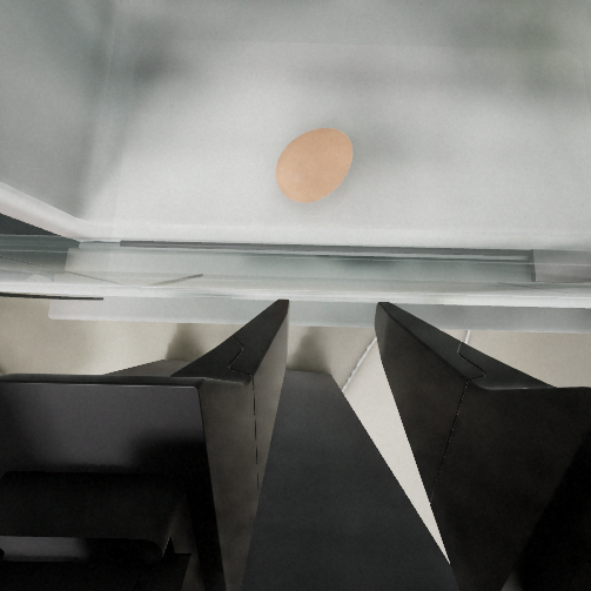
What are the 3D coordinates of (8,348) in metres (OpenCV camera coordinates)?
(-0.845, 0.153, 0.930)

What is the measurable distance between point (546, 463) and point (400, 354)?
4.5cm

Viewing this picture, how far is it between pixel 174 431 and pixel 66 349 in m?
1.116

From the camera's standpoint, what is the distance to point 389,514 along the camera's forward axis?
240 mm

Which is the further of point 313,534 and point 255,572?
point 313,534

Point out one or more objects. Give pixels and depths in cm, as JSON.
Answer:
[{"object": "brown egg", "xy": [308, 170], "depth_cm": 18.0}]

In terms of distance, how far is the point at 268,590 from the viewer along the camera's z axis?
167 mm

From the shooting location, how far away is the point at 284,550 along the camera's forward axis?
7.68 inches

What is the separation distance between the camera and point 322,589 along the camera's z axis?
0.170 metres

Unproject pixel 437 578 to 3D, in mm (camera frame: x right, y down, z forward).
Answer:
(82, 161, 182)

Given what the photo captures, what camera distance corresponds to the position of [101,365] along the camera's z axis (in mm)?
920

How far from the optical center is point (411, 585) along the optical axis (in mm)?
176

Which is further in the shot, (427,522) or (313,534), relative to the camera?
(427,522)

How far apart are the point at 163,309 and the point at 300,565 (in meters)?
0.201

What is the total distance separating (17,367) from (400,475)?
114.9cm

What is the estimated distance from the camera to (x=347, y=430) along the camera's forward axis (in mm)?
420

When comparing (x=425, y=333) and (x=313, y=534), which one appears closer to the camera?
(x=425, y=333)

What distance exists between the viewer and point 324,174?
18.3 centimetres
